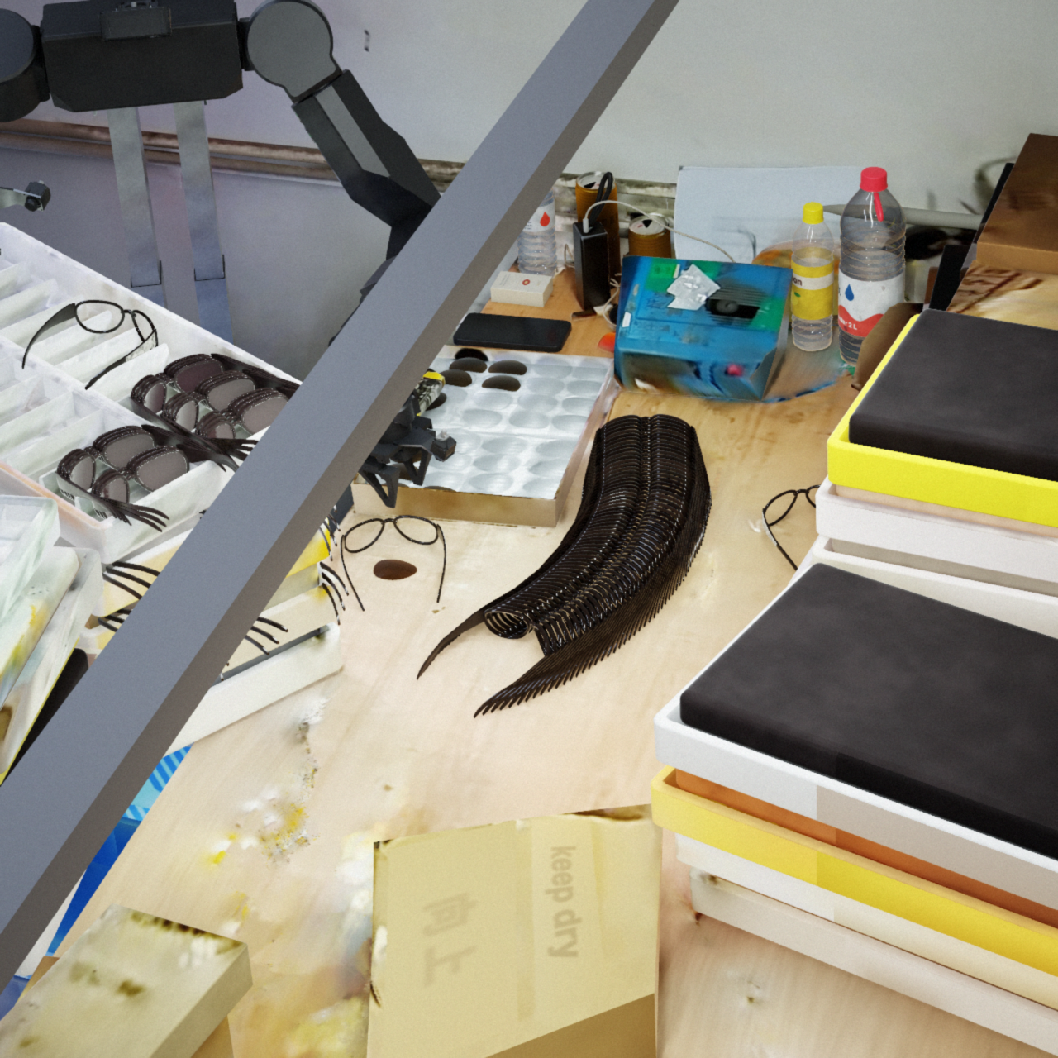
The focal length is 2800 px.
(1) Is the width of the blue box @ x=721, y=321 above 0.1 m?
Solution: Yes
